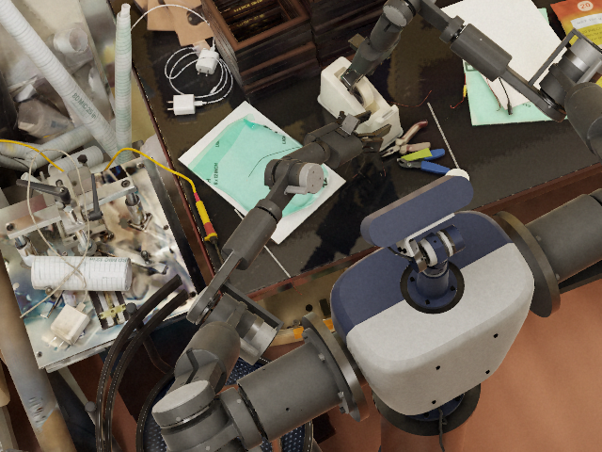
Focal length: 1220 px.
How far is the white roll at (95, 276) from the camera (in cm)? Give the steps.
Physical size ≈ 6.9 cm
Edge pixels: (95, 257), (95, 290)
Apparent size = 290 - 257 = 33 px
Depth = focal length · physical size / apparent size = 1220 · 6.9 / 33 = 255.1 cm
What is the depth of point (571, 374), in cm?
336.9
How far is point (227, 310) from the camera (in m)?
2.076
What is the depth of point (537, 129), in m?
2.617
